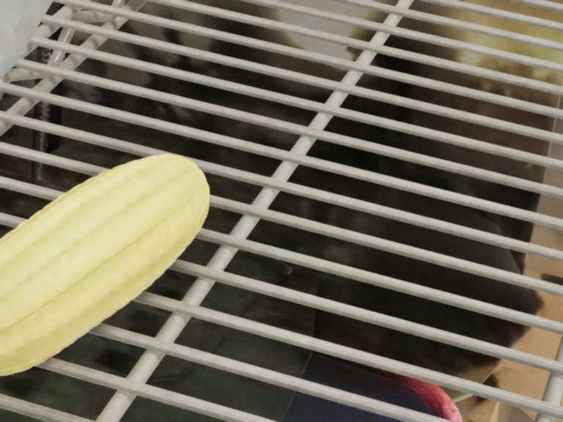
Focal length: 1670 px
The z-distance from the camera to the yellow corn at pixel (51, 282) is 424 mm.
In this image, the depth of the spot at pixel (86, 157) is roughly 1311 mm.
The camera is separated from the spot at pixel (294, 137) by 1323 mm.
From where the picture was taken, the spot at pixel (427, 84) is about 609 mm away.
